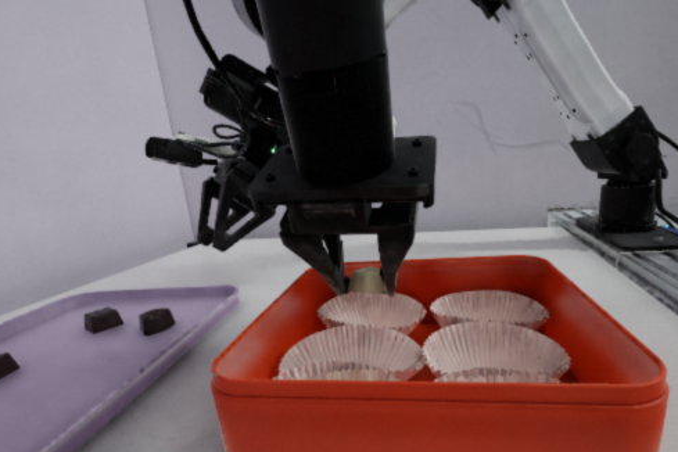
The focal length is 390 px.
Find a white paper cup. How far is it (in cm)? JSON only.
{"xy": [491, 302], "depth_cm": 31.4}
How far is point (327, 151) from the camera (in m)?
0.194
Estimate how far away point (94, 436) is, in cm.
22.7
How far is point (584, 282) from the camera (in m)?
0.401
